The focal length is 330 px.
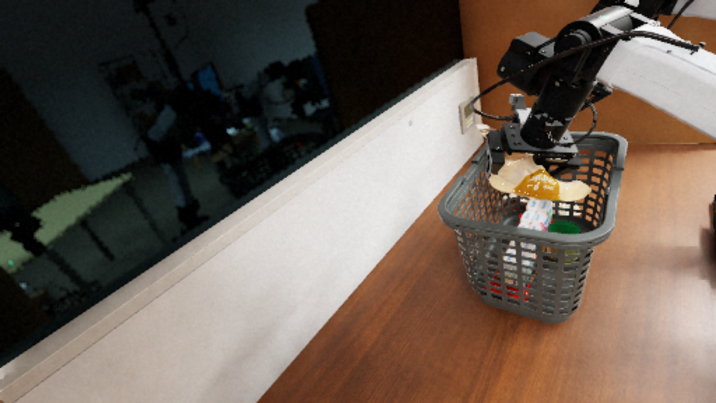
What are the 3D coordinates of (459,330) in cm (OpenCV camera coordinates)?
(23.2, 29.6, 76.2)

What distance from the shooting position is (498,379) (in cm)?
64.9

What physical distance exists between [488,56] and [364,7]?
0.69 metres

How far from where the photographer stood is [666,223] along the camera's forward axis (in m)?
0.87

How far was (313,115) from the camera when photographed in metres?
0.83

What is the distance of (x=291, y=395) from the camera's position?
734 millimetres

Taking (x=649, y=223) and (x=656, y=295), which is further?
(x=649, y=223)

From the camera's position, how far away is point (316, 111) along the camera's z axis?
83.2 centimetres

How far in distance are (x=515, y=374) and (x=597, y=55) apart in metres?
0.57

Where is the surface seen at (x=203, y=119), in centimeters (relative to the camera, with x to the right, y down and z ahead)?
(-28.9, -15.3, 62.3)

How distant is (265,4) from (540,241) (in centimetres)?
69.9

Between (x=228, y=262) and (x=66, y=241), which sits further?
(x=228, y=262)

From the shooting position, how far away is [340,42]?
0.86m

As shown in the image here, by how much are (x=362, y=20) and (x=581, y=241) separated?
76.2 cm

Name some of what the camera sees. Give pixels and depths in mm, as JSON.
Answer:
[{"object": "grey plastic basket", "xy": [558, 297], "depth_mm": 647}]

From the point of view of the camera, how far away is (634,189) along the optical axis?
3.343 ft

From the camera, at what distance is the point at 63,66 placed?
0.47m

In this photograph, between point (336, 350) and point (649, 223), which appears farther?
point (649, 223)
